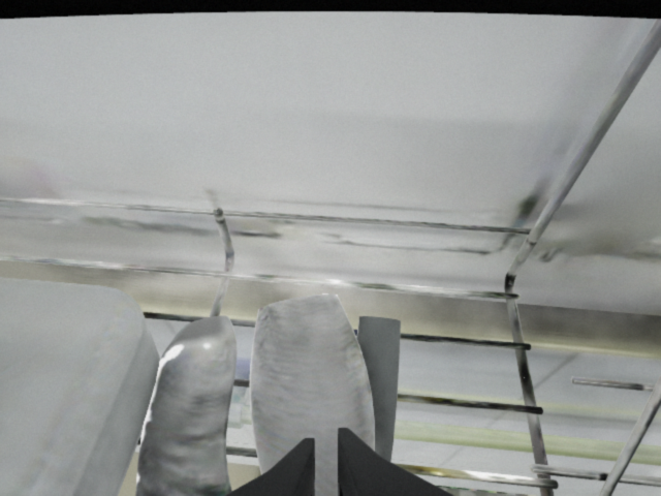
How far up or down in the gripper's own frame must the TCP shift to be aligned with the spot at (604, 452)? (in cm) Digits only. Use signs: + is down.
11.5
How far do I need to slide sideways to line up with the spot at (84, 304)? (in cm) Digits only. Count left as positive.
8.7
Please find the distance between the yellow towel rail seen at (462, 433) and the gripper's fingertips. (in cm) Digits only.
23.2
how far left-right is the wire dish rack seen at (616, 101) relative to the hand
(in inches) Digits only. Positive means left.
-3.3
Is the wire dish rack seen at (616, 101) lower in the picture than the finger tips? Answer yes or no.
No
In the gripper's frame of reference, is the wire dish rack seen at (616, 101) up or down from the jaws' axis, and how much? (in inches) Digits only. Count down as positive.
-3.8
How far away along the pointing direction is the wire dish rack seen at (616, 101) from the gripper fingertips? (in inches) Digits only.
0.9
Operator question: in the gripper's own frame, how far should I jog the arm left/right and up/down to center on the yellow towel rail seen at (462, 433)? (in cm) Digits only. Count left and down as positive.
(-9.7, 10.6)
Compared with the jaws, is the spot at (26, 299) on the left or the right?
left
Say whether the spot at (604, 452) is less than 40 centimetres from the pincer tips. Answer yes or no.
Yes
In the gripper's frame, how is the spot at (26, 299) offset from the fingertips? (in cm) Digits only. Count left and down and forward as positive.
(10.9, -3.2, 4.4)
